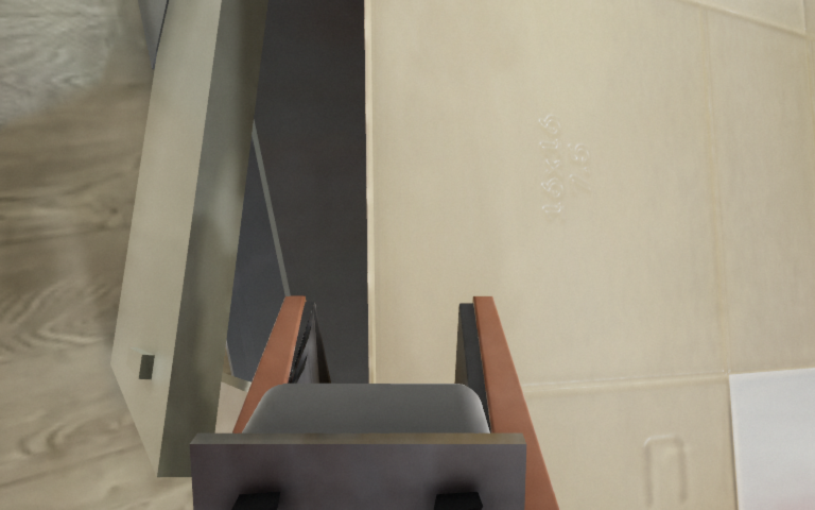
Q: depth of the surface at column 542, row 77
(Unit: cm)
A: 24.1 centimetres
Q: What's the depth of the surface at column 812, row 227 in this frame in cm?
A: 30.3 centimetres
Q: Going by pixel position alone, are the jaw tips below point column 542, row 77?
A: Yes
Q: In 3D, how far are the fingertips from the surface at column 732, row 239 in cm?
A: 19.9 centimetres
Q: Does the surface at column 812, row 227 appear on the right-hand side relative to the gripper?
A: Yes
